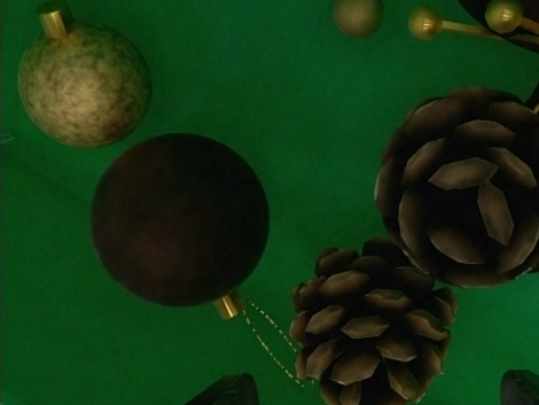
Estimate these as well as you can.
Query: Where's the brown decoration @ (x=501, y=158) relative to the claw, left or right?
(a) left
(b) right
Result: (b)
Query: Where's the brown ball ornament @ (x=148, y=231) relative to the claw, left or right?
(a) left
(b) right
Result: (a)
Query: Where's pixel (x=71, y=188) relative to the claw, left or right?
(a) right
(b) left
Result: (b)
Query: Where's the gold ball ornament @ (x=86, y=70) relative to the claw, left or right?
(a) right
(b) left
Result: (b)
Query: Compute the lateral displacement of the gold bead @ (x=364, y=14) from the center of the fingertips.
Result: 1 mm to the left
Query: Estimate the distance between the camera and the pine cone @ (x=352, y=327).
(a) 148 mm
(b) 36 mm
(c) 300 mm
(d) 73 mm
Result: (a)
